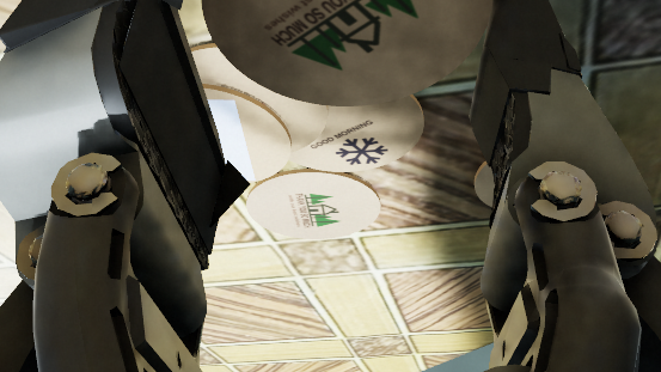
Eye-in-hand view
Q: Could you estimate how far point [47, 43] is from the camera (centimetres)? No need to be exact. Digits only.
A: 9
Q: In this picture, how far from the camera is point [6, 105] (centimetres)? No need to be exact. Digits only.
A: 8
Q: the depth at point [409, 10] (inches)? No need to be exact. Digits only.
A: 5
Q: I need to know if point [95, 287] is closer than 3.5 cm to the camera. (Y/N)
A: N
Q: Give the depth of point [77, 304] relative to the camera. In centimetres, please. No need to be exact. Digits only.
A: 7
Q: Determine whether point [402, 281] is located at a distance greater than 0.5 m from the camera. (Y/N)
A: N
